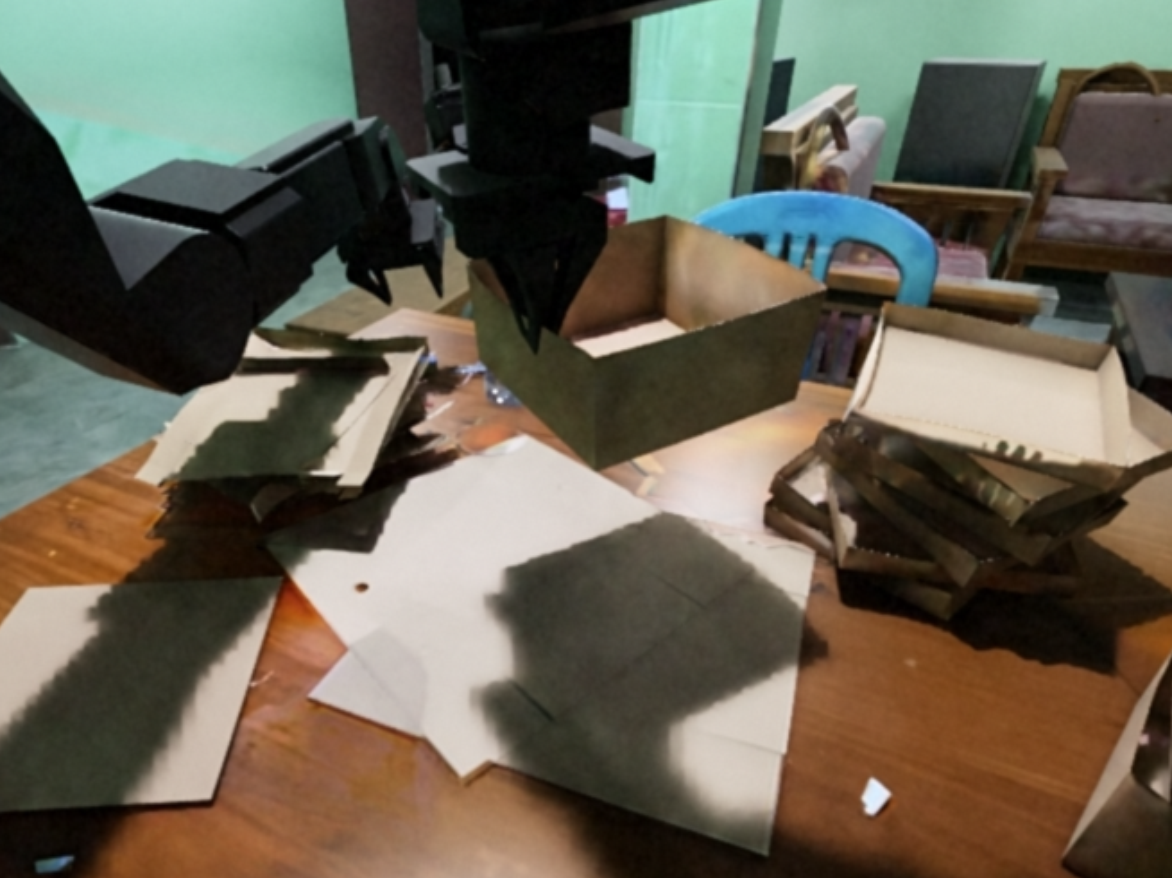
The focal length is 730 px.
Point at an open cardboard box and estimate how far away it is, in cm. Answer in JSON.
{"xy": [654, 305], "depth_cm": 54.0}
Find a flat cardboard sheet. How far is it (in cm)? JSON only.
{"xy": [495, 549], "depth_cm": 58.9}
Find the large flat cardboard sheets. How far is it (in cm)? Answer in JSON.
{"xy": [721, 708], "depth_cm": 45.0}
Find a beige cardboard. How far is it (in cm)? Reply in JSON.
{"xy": [414, 344], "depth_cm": 69.3}
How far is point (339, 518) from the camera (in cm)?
62.3
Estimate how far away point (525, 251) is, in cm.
32.8
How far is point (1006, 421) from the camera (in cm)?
47.5
